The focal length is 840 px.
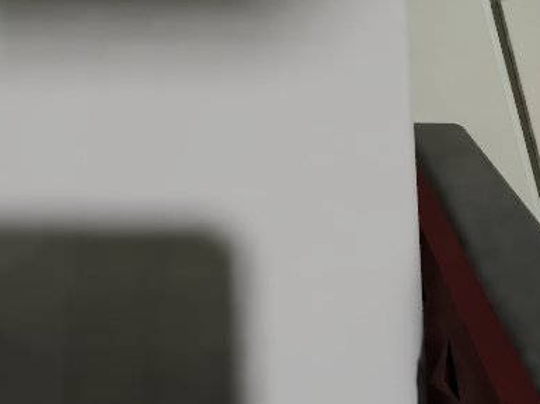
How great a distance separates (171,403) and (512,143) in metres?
0.109

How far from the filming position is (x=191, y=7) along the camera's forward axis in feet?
0.182

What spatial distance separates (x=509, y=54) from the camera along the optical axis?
14.1 cm

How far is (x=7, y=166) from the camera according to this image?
5.1cm

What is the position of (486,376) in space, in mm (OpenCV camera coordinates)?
(10, 8, 42)

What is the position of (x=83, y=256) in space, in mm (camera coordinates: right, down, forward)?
(-11, 3, 50)

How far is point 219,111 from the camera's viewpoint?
0.175 ft

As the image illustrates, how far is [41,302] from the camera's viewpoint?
1.93 inches

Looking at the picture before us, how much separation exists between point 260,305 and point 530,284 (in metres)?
0.015

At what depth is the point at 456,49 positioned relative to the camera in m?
0.144

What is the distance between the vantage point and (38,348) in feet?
0.159

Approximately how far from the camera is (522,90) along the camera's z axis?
5.58 inches

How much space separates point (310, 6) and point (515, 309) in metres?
0.024

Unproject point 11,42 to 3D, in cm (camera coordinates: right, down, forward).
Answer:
(-1.7, -1.0, 5.4)

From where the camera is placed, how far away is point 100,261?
0.164 feet
